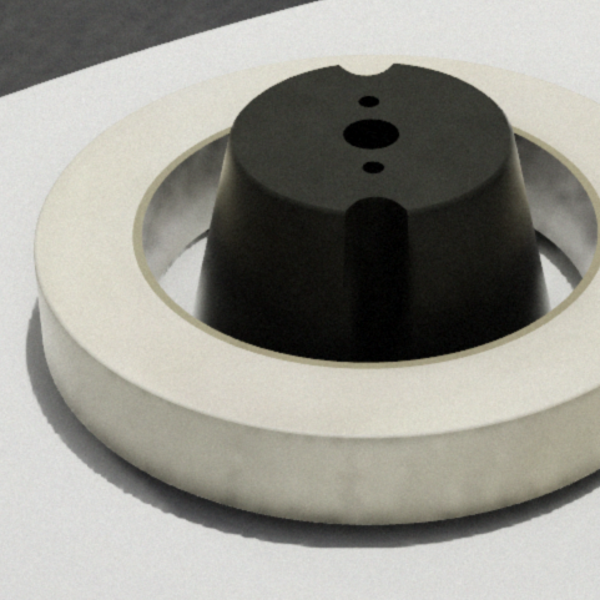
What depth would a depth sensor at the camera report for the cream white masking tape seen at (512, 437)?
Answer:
around 36.8 centimeters
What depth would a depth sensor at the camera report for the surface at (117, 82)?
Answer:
around 48.4 centimeters
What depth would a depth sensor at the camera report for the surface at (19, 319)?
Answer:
around 42.0 centimeters
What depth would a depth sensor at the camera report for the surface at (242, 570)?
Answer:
around 36.7 centimeters
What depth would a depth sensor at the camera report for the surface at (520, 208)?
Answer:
around 39.5 centimeters
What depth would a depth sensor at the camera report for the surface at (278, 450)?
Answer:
around 36.7 centimeters
